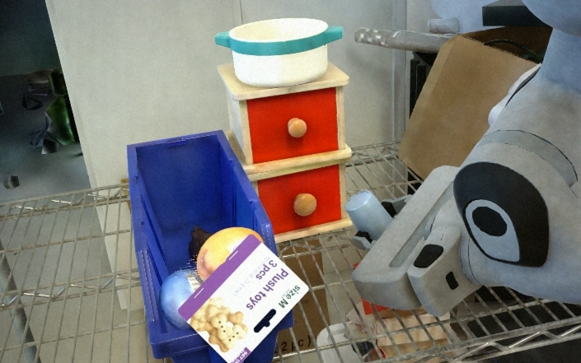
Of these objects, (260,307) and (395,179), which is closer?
(260,307)

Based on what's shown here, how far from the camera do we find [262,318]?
0.553m

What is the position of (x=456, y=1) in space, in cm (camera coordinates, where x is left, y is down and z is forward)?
(-38.3, -41.8, 138.6)

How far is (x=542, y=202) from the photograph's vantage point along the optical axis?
19.25 inches

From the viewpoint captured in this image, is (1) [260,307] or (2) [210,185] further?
(2) [210,185]

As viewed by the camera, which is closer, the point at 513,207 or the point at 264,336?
the point at 513,207

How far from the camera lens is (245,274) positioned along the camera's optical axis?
0.559m

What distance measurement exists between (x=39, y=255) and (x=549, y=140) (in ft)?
6.868

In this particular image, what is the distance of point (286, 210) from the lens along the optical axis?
2.685 ft

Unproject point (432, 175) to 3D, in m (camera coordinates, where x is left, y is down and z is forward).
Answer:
(-0.173, -0.007, 0.734)

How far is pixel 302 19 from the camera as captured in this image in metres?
0.799

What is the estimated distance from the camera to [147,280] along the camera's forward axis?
0.580 meters

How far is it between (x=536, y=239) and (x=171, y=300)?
0.331m

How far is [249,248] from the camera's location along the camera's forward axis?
0.563m

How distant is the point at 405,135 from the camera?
104.1cm

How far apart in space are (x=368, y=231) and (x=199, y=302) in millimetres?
251

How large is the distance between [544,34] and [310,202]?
0.530 metres
